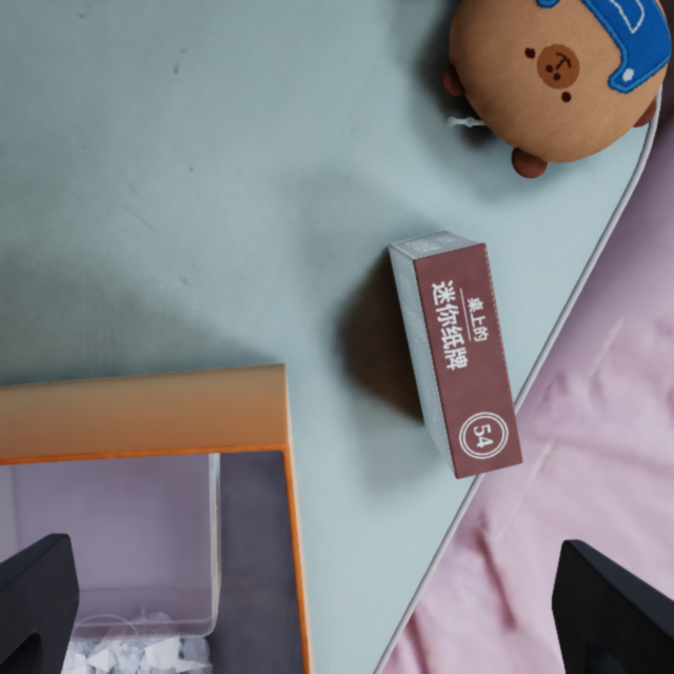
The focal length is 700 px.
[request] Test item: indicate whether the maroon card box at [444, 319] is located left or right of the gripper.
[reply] Easy: right.
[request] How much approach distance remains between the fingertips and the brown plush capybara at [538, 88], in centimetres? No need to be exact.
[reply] The brown plush capybara at [538, 88] is 10 centimetres ahead.
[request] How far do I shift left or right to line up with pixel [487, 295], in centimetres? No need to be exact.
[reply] Should be 4 centimetres right.
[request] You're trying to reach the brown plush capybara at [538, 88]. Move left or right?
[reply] Going by the photo, right.
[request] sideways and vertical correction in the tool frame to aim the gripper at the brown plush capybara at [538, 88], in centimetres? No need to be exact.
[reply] The alignment correction needed for the brown plush capybara at [538, 88] in the gripper frame is 6 centimetres right and 6 centimetres up.
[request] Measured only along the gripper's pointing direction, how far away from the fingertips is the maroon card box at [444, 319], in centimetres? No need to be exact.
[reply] About 8 centimetres, forward only.
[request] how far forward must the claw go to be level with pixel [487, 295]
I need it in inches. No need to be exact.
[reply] 3 inches or so.
